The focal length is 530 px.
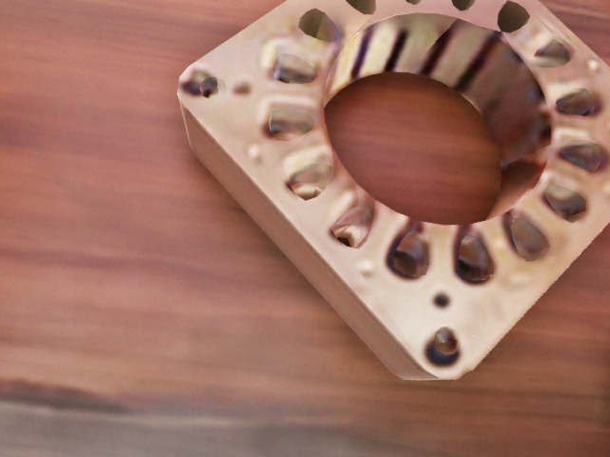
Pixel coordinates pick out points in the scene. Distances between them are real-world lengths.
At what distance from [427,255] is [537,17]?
60mm

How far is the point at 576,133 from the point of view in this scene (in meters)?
0.105

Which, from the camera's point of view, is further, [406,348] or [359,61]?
[359,61]

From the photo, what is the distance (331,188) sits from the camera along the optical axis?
96 millimetres

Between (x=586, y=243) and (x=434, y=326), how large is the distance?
35 millimetres

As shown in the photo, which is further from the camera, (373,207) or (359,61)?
(359,61)

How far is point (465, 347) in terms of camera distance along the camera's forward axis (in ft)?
0.297

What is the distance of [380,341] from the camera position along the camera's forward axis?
0.100m

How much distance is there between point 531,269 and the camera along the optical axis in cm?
9.6

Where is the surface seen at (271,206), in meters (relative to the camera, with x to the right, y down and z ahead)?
(-0.006, -0.004, 0.097)

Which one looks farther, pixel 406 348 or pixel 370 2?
pixel 370 2

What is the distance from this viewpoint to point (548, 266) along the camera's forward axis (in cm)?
9.6

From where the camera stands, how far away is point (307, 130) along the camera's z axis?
4.15 inches

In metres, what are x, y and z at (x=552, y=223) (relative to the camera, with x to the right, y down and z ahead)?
(0.047, -0.001, 0.099)

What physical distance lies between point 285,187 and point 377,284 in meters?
0.024

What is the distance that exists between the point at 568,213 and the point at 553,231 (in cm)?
1.1

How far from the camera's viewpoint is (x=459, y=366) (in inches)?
3.53
